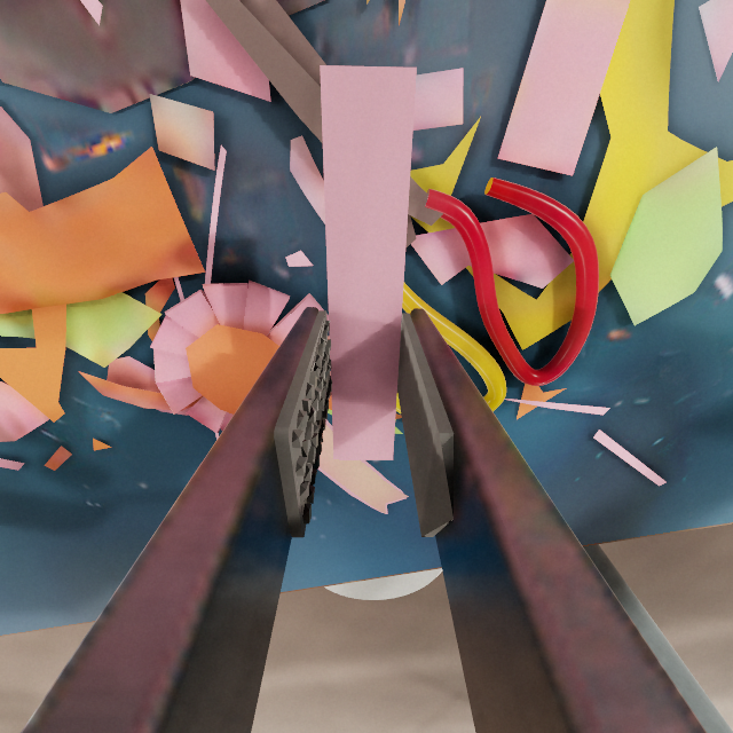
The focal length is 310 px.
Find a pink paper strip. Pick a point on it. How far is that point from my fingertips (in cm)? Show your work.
Where the fingertips would meet: at (364, 350), depth ~ 9.1 cm
Pink paper strip: at (364, 96), depth ~ 6.6 cm
Ahead = object depth - fingertip depth = 6.6 - 9.1 = -2.5 cm
Right of the fingertips ~ 0.0 cm
Down from the fingertips ~ -5.3 cm
Straight-line distance = sqrt(ahead**2 + right**2 + down**2) = sqrt((-2.5)**2 + 0.0**2 + (-5.3)**2) = 5.9 cm
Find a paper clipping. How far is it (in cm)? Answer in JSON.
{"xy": [117, 220], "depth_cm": 11.4}
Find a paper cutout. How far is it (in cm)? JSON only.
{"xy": [568, 40], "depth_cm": 9.9}
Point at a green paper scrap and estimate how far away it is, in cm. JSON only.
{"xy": [671, 215], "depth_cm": 12.1}
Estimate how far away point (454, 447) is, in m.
0.044
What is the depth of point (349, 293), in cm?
8.2
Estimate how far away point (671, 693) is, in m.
0.020
